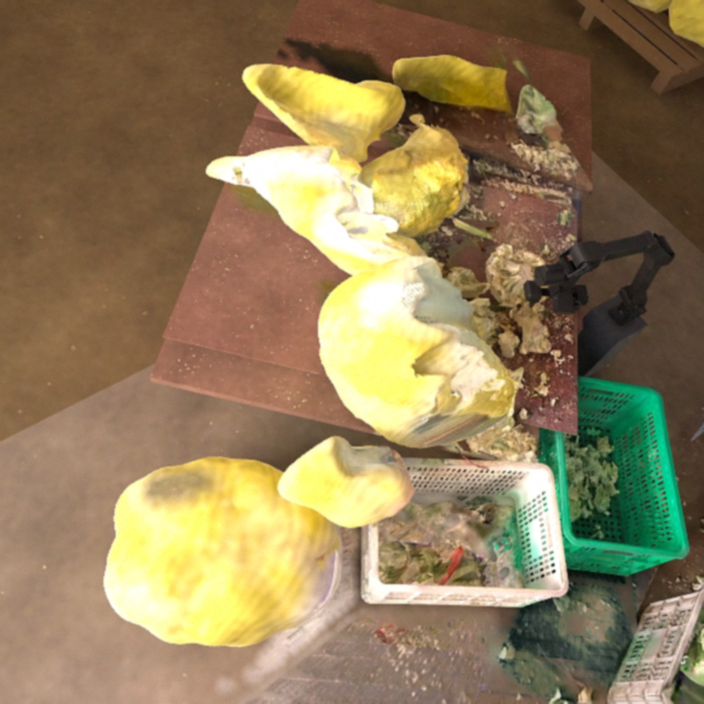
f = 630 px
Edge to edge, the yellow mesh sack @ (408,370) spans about 0.43 metres.
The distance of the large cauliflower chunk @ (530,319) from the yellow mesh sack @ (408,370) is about 0.59 metres.
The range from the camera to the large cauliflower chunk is 1.93 metres.
